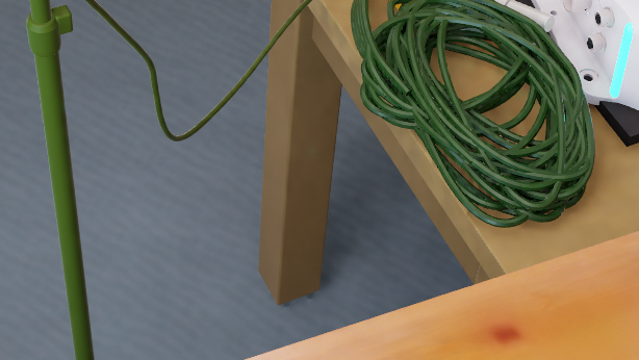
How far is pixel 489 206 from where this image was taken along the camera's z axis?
3.568ft

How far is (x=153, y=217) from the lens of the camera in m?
1.829

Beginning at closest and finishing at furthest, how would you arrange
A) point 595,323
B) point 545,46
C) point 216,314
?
point 595,323 < point 545,46 < point 216,314

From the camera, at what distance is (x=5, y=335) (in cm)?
169.9

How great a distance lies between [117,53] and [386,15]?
0.861 meters

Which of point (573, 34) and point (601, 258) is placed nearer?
point (601, 258)

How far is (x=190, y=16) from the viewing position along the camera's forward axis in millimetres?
2081

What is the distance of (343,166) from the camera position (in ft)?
6.254

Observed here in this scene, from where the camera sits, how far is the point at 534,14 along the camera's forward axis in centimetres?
119.2

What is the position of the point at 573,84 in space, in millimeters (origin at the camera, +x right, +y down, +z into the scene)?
(209, -78, 1138)

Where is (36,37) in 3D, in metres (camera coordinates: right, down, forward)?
(-0.161, -0.081, 0.792)

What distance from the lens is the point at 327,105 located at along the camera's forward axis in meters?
1.472

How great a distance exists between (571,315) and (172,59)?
4.114 feet

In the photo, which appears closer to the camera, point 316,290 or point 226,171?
point 316,290

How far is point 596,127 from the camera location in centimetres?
116.9

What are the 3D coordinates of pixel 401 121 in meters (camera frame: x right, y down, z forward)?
(0.067, -0.048, 1.134)

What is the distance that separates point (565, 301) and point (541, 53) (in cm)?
35.0

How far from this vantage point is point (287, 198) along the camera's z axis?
156.9cm

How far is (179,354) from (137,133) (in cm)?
36.7

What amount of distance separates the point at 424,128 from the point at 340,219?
744 mm

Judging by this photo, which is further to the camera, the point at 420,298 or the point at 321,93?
the point at 420,298

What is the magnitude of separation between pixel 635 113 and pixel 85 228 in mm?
870

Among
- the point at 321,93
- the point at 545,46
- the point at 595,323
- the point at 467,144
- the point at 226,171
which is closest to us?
the point at 595,323
